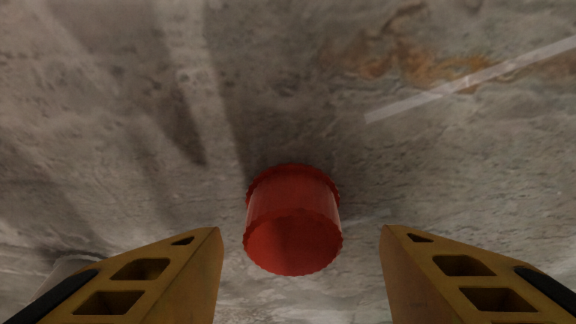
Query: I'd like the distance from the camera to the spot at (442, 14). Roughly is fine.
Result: 3 inches
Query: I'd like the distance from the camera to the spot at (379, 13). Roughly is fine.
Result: 3 inches
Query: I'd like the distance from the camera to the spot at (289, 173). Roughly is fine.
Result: 4 inches
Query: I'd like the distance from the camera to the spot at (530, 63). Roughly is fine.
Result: 3 inches
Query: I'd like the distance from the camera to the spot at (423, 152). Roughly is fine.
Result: 4 inches
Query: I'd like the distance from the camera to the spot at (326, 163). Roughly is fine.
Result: 4 inches
